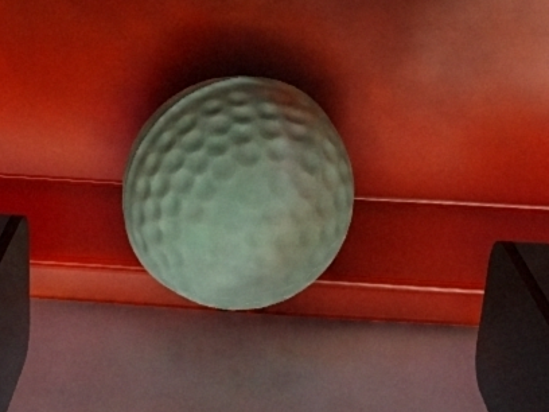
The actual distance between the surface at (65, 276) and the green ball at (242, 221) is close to 51 millimetres.
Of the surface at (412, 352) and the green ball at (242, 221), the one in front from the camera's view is the green ball at (242, 221).
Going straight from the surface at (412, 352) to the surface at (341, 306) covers 16 millimetres.
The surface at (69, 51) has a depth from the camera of 208 millimetres.
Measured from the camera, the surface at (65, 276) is 216 millimetres away.
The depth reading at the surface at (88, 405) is 194 millimetres.
